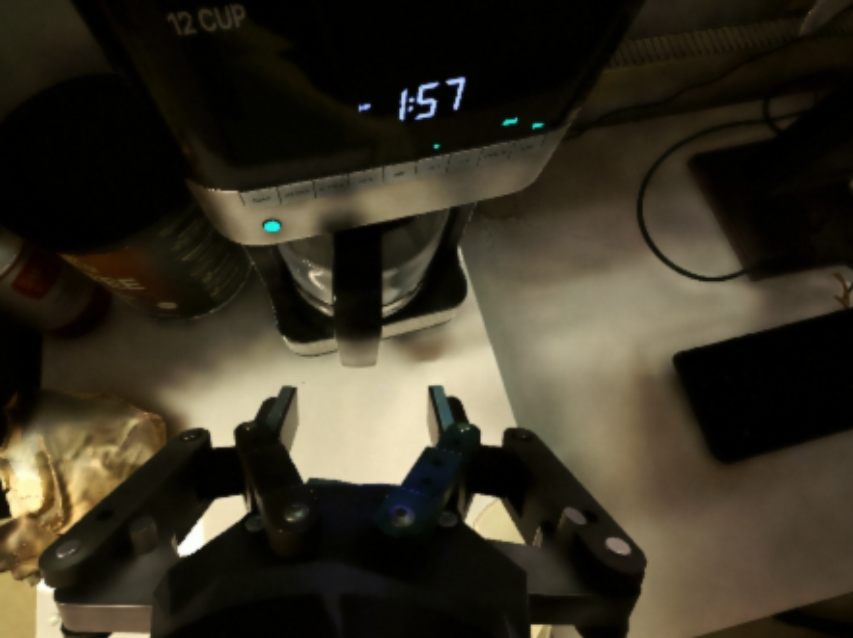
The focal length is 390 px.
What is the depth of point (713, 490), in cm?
53.0
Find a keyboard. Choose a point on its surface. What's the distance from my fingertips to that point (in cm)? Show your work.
Where the fingertips would meet: at (363, 399), depth ≈ 19.3 cm
Keyboard: at (803, 359), depth ≈ 56.3 cm
Ahead = object depth − fingertip depth = 56.3 − 19.3 = 37.0 cm
Right of the fingertips ≈ 61.6 cm
Down from the fingertips ≈ -0.4 cm
Total distance = √(ahead² + right² + down²) = √(37.0² + 61.6² + (-0.4)²) = 71.9 cm
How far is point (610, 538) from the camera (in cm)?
9.3
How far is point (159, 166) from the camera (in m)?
0.308
